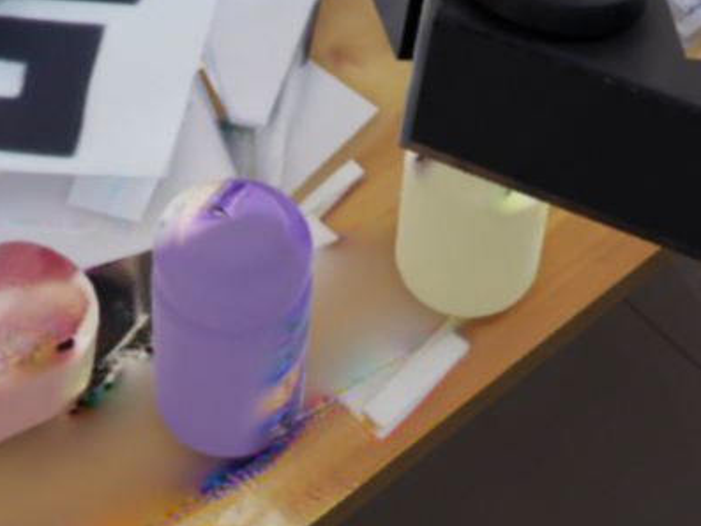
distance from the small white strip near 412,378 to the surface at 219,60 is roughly 0.22 m
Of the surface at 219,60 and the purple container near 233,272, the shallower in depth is the purple container near 233,272.
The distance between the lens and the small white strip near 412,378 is 1.61 m.
